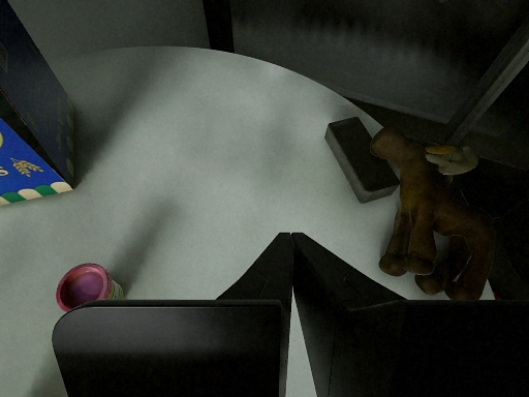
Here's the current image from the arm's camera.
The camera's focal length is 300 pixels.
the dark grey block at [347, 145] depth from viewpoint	42.2 cm
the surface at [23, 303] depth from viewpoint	34.5 cm
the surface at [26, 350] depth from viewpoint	32.2 cm
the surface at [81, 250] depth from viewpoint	37.6 cm
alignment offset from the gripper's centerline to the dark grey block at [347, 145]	right by 10.6 cm; down by 2.3 cm
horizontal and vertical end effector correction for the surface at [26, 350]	left by 26.1 cm; down by 20.8 cm
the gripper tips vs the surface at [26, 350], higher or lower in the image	higher
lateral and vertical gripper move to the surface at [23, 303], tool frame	left by 28.3 cm; down by 17.6 cm
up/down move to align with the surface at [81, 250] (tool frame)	down by 13.6 cm
